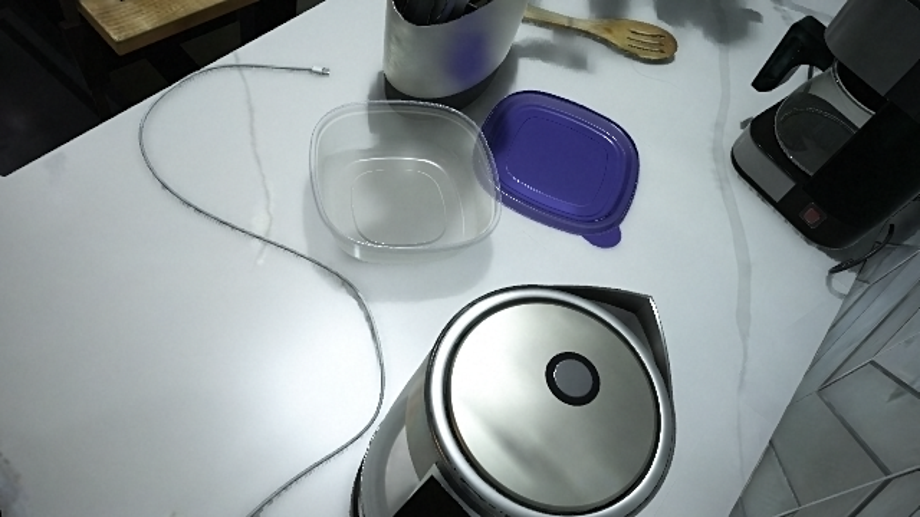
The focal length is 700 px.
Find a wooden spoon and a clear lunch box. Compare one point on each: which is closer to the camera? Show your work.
Wooden spoon: at (660, 39), depth ≈ 86.3 cm
Clear lunch box: at (440, 157), depth ≈ 69.5 cm
Depths: 69.5 < 86.3
Closer to the camera: clear lunch box
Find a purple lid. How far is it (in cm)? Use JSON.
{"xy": [578, 185], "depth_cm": 71.9}
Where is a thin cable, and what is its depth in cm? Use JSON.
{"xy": [378, 345], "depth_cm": 57.2}
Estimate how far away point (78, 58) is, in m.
1.029
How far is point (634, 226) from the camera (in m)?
0.708
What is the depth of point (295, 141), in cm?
67.5
